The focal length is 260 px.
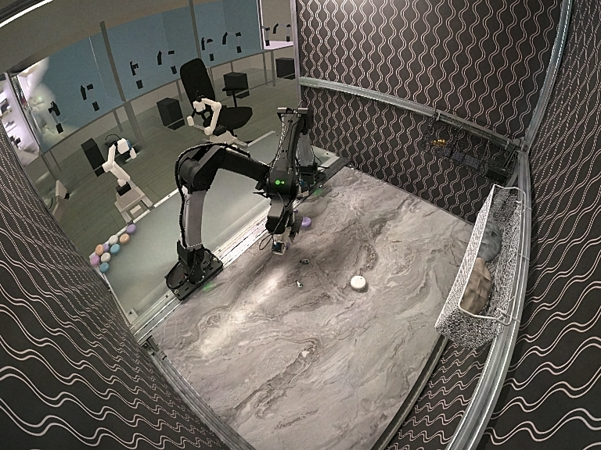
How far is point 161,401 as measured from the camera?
42.6 centimetres

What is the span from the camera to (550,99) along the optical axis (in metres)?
0.51

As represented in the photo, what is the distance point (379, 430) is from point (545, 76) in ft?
3.78

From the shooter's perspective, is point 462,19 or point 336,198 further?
point 336,198

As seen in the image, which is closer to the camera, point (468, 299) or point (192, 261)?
point (468, 299)

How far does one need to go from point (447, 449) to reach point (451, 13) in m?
1.07

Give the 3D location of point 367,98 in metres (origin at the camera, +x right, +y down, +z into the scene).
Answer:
(0.274, -0.517, 0.977)

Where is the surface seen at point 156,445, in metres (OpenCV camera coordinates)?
(-0.209, 0.320, 0.247)

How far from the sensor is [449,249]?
2.906ft

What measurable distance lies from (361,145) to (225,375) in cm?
109.3

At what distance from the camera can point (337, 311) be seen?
2.481ft

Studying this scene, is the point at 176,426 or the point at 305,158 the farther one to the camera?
the point at 305,158

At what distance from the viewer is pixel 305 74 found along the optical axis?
1.11 m

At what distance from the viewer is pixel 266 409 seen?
562mm

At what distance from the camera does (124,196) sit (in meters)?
1.05

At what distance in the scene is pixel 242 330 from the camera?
0.72 metres

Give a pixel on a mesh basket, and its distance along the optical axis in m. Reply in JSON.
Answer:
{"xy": [442, 314], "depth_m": 0.409}

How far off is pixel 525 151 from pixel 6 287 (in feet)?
4.12
